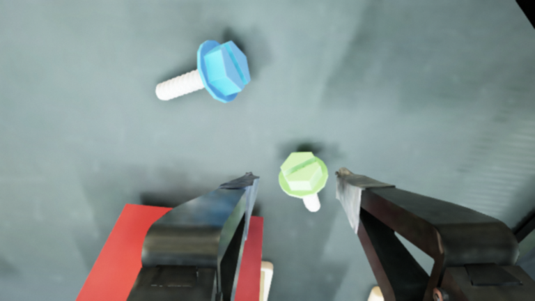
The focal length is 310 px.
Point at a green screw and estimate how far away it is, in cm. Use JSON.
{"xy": [295, 171], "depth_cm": 20.9}
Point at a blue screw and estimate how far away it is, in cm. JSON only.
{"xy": [228, 63], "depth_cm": 16.2}
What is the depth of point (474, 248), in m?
0.080
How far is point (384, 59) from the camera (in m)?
0.185
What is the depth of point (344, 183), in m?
0.145
